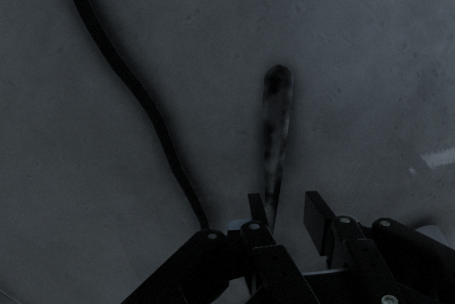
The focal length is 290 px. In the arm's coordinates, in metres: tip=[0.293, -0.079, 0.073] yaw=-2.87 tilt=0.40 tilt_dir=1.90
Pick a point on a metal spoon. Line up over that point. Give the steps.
Metal spoon: at (276, 139)
Spot straight below the gripper: (277, 189)
Gap right in the image ≈ -0.002 m
Gap up in the image ≈ 0.033 m
Image right, in the arm's axes = (cos(yaw), sin(yaw)) = (cos(-2.87), sin(-2.87)) = (-0.963, -0.268)
Image up, in the arm's axes = (-sin(yaw), cos(yaw)) = (0.268, -0.963)
Move = gap right × image right + gap up × image up = -0.002 × (-0.963, -0.268) + 0.033 × (0.268, -0.963) = (0.011, -0.031) m
Target = tip + move = (0.293, -0.079) + (0.011, -0.031) = (0.304, -0.110) m
Length of the move = √(0.011² + (-0.031)²) = 0.033 m
Lined up already (within 0.02 m)? 0.033 ≥ 0.02, so no
